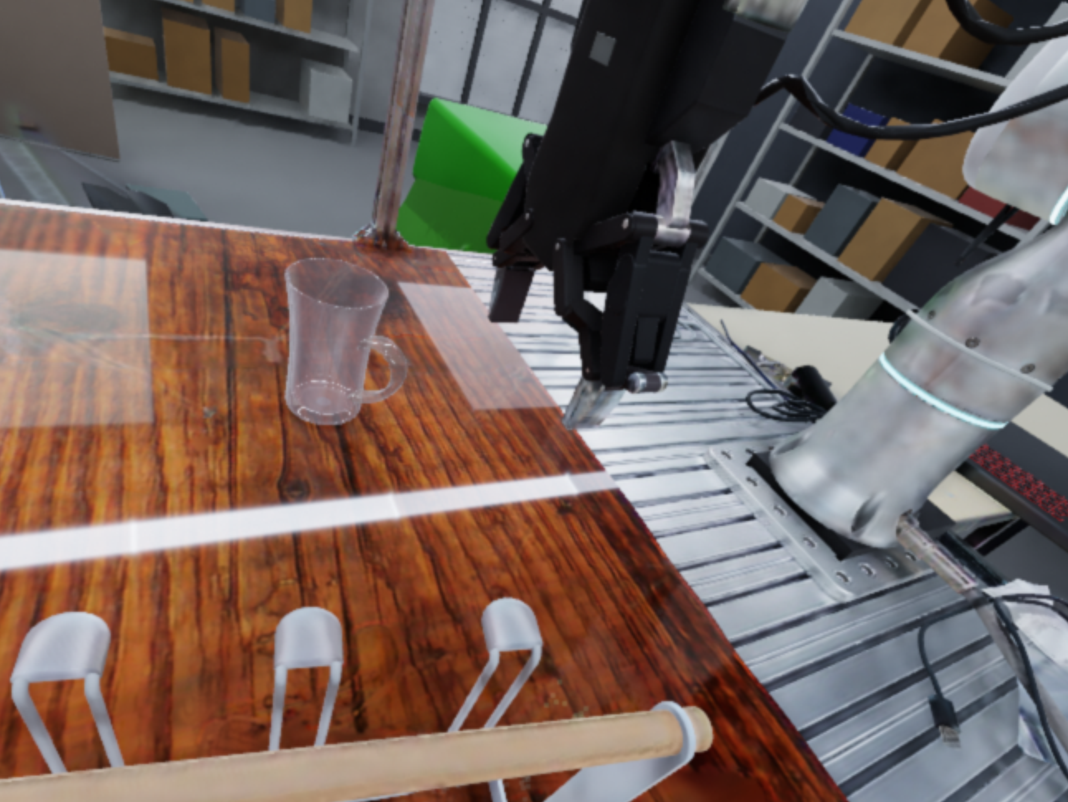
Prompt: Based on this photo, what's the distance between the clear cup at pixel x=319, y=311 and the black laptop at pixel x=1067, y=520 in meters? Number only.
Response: 1.149

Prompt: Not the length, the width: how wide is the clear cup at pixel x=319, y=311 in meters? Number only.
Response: 0.087

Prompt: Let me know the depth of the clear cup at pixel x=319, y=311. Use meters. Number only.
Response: 0.438

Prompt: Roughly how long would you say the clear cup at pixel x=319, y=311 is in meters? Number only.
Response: 0.144

